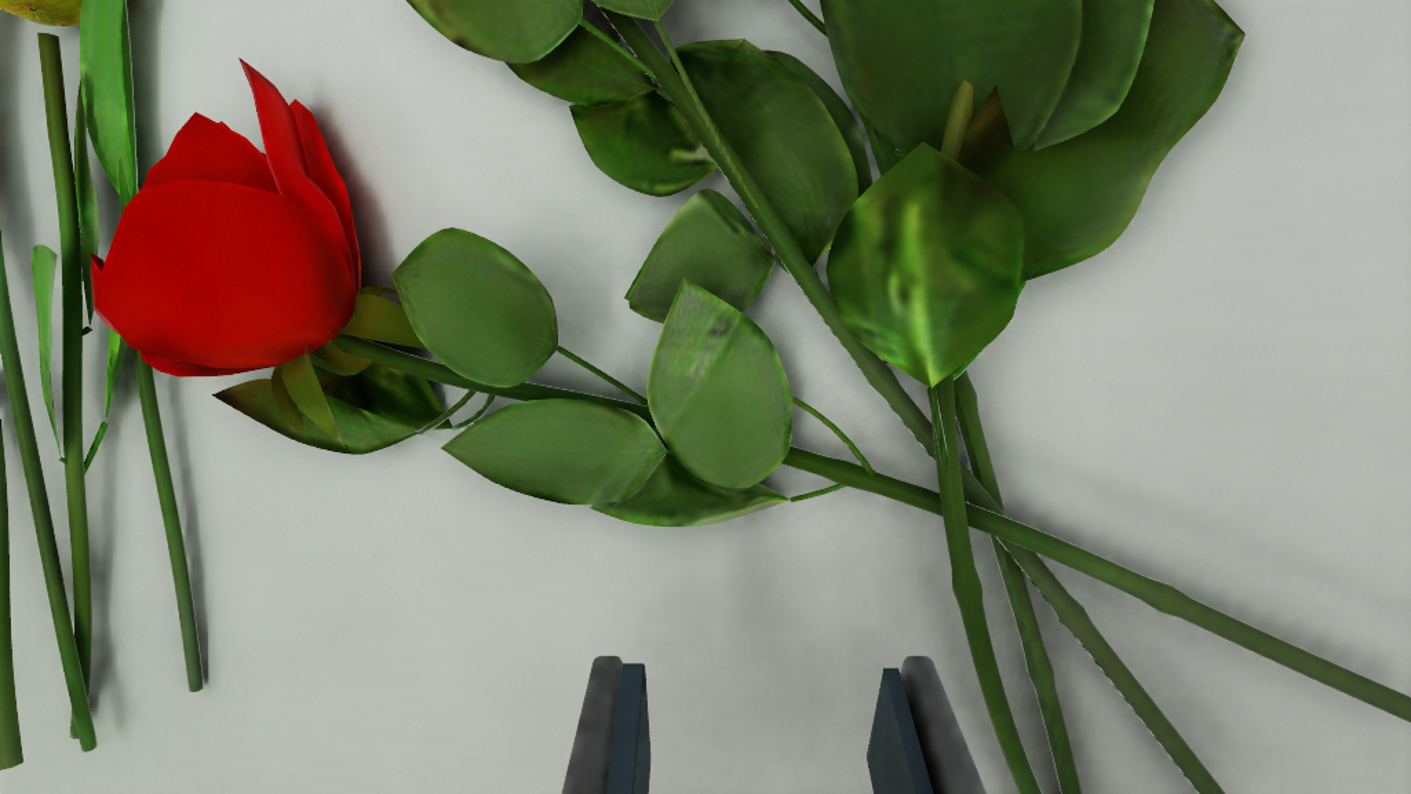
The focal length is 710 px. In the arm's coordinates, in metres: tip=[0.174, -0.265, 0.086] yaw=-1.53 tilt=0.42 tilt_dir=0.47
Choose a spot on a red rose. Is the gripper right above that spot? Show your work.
Red rose: at (221, 281)
Spot straight below the gripper: (797, 509)
Offset right in the picture ≈ -0.134 m
Offset up in the picture ≈ 0.061 m
Picture right, in the arm's axes = (cos(yaw), sin(yaw)) = (cos(-1.53), sin(-1.53)) = (0.041, -0.999)
Picture up, in the arm's axes = (-sin(yaw), cos(yaw)) = (0.999, 0.041)
Move = offset right * picture right + offset up * picture up = -0.134 * (0.041, -0.999) + 0.061 * (0.999, 0.041) = (0.055, 0.136) m
New position = tip + move = (0.174, -0.265) + (0.055, 0.136) = (0.229, -0.129) m
Distance to move = sqrt(0.055^2 + 0.136^2) = 0.147 m
Lined up (within 0.02 m)? 0.147 >= 0.02, so no
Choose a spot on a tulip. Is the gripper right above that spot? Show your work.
Tulip: at (37, 513)
Spot straight below the gripper: (797, 509)
Offset right in the picture ≈ -0.237 m
Offset up in the picture ≈ -0.011 m
Picture right, in the arm's axes = (cos(yaw), sin(yaw)) = (cos(-1.53), sin(-1.53)) = (0.041, -0.999)
Picture up, in the arm's axes = (-sin(yaw), cos(yaw)) = (0.999, 0.041)
Move = offset right * picture right + offset up * picture up = -0.237 * (0.041, -0.999) + (-0.011) * (0.999, 0.041) = (-0.021, 0.236) m
New position = tip + move = (0.174, -0.265) + (-0.021, 0.236) = (0.153, -0.029) m
Distance to move = sqrt((-0.021)^2 + 0.236^2) = 0.237 m
Lined up (within 0.02 m)? 0.237 >= 0.02, so no
